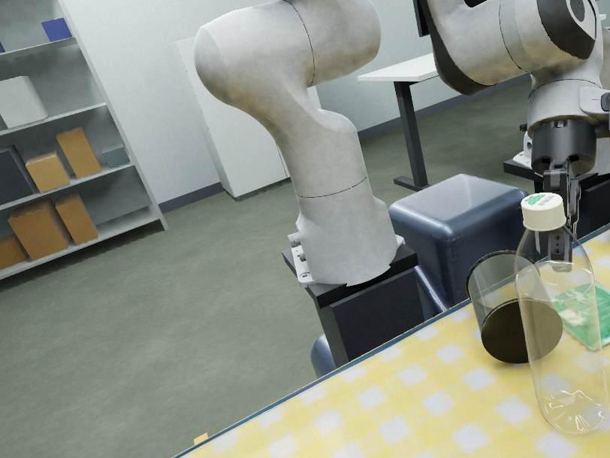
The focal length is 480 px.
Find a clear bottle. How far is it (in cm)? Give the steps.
Pixel: (580, 398)
Opposite edges: (525, 335), (600, 326)
Size in pixels = √((600 − 525)² + (335 − 326)²) = 76 px
Physical size ≈ 5.8 cm
Depth = focal length × physical size ÷ size in pixels = 480 × 5.8 ÷ 76 = 36.6 cm
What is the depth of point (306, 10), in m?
0.58
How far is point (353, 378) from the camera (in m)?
0.55
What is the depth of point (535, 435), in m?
0.43
